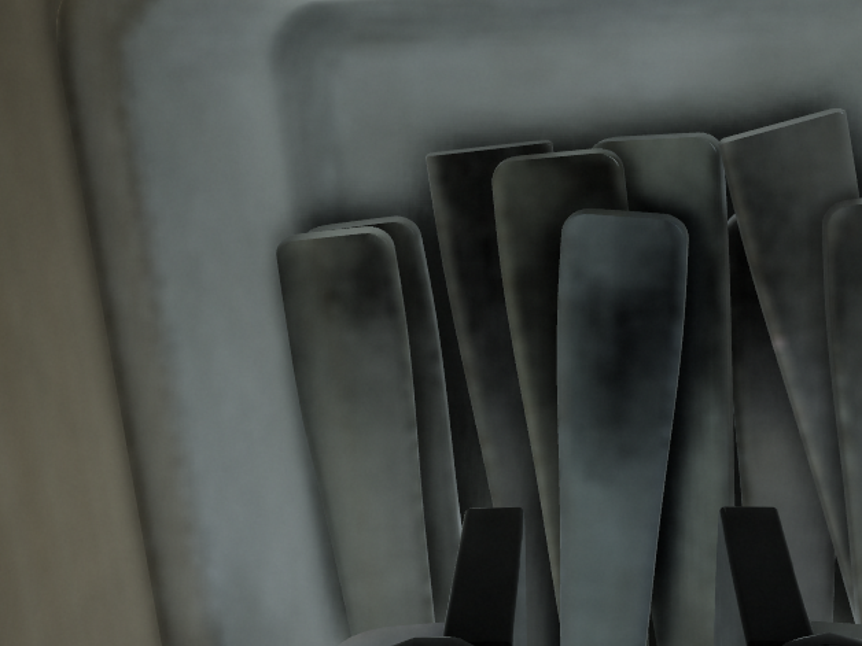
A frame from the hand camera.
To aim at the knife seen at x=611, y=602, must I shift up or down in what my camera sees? As shown by the wrist cam, the gripper reaches the knife seen at x=611, y=602 in aim by moving down.
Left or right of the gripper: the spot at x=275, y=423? Relative to the end effector, the spot at x=275, y=423 falls on the left.
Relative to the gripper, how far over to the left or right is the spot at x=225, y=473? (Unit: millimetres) Lining my fingers up with the spot at x=225, y=473 takes a sideways move of 50 mm left.
